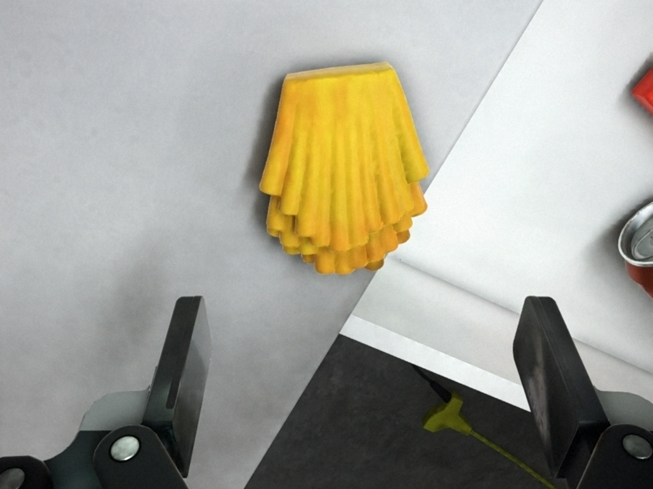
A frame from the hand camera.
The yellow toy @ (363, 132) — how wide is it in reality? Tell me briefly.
Looks like 4.9cm.

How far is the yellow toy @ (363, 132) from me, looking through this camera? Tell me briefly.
17.0cm from the camera.

